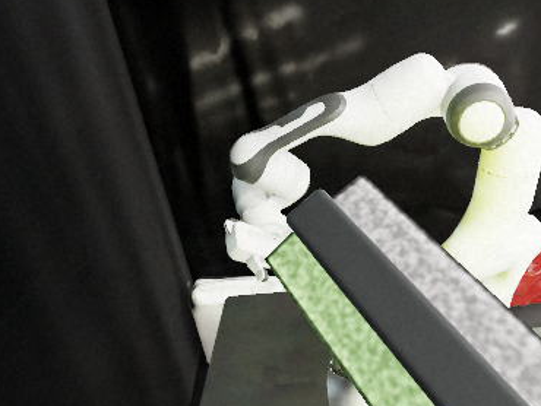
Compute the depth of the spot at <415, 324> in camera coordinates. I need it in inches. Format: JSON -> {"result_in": 12.5}
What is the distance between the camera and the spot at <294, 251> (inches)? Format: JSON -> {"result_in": 17.4}
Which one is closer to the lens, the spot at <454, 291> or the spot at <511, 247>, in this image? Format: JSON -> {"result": "spot at <454, 291>"}
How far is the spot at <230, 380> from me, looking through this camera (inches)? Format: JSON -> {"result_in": 43.9}
